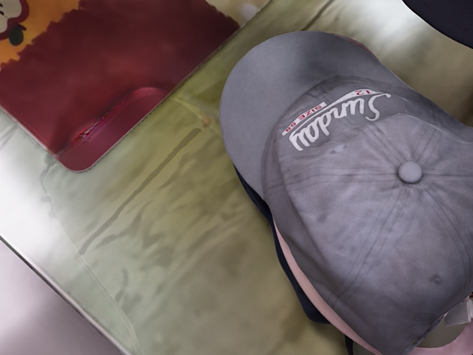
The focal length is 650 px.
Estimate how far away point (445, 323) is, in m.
0.50
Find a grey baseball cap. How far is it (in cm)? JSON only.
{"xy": [407, 228], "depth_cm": 42.8}
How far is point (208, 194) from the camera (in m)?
0.61
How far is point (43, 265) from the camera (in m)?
0.57
